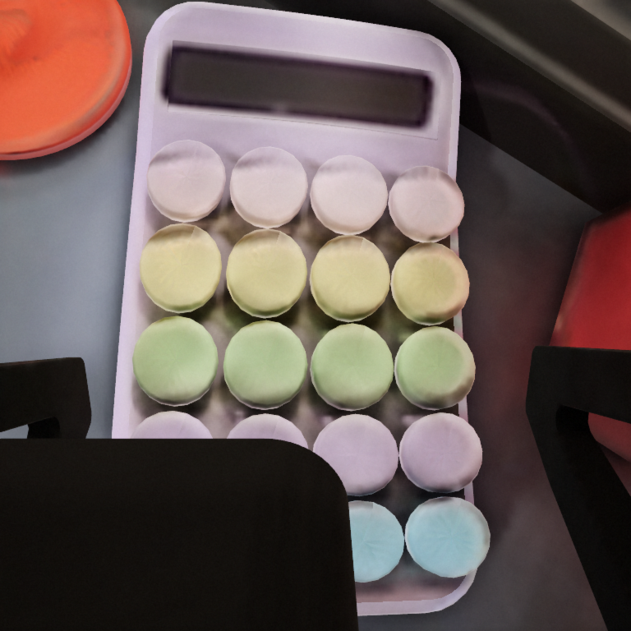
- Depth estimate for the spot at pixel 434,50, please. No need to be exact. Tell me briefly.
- 17 cm, roughly.
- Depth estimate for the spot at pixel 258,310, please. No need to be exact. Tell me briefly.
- 14 cm, roughly.
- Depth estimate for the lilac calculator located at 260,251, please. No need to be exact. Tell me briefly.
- 14 cm, roughly.
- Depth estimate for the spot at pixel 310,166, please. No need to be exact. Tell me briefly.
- 16 cm, roughly.
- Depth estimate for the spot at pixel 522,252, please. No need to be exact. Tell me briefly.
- 19 cm, roughly.
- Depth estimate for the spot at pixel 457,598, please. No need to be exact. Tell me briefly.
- 14 cm, roughly.
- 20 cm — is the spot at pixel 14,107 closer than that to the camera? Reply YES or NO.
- YES
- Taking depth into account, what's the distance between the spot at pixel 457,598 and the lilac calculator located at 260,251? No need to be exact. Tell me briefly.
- Around 9 cm, point to point.
